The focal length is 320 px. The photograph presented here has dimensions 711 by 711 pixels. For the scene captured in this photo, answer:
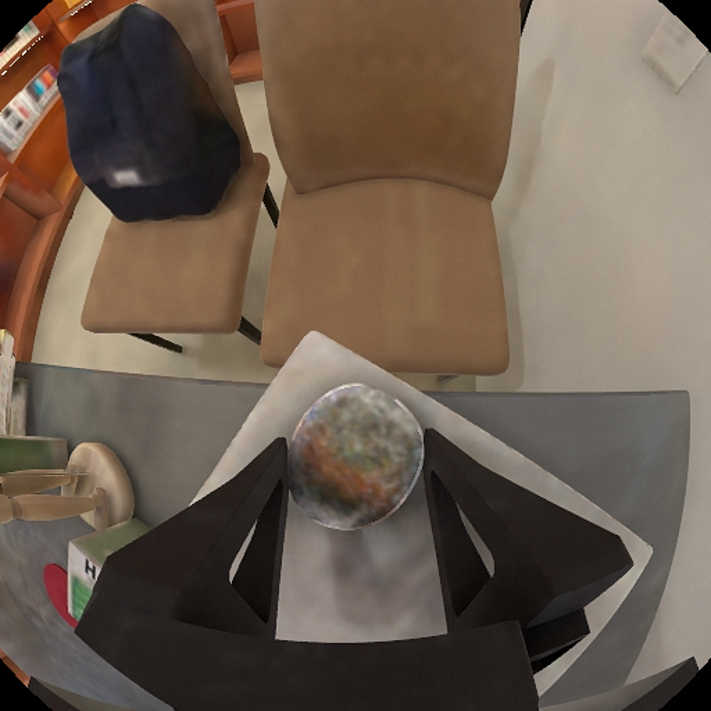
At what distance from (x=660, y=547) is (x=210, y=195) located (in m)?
0.842

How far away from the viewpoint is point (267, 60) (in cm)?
32.1

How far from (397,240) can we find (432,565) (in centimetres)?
53.2

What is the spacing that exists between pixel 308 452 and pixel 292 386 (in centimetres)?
3.0

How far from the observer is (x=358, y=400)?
0.112 meters

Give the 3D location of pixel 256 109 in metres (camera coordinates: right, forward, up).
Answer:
(-0.498, 1.230, 1.237)

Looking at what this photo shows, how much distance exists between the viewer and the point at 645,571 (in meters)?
0.161

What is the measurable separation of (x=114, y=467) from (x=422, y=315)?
0.473 metres

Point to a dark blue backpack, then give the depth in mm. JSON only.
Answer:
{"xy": [149, 81], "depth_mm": 290}

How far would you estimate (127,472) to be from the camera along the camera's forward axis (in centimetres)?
20.0

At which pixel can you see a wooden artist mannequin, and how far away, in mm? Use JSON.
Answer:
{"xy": [106, 500], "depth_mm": 175}

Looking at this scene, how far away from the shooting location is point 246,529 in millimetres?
64

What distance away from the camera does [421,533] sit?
4.51 inches

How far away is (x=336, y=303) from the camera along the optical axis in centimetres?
53.4

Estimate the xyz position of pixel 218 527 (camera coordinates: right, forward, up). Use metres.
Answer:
(-0.027, 0.054, -0.034)

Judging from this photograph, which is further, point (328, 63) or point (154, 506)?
point (328, 63)

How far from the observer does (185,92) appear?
1.163 feet

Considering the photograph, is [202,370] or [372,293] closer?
[372,293]

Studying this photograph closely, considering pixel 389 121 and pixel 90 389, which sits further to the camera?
pixel 389 121
